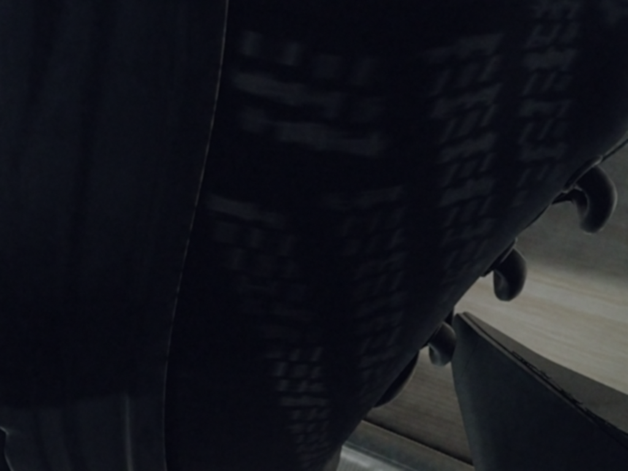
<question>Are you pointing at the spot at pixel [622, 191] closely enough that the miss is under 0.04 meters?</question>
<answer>No.</answer>
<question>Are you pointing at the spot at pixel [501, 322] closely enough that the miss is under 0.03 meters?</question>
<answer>No.</answer>
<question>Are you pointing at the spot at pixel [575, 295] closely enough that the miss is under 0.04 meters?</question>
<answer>No.</answer>
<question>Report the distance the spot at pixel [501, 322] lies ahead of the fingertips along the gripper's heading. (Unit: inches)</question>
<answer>Roughly 0.7 inches ahead of the tips.</answer>
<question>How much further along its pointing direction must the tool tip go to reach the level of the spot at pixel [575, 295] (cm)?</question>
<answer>About 1.4 centimeters, forward only.</answer>
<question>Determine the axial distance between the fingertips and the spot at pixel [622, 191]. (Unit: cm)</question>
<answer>1.9 centimeters in the pointing direction.</answer>
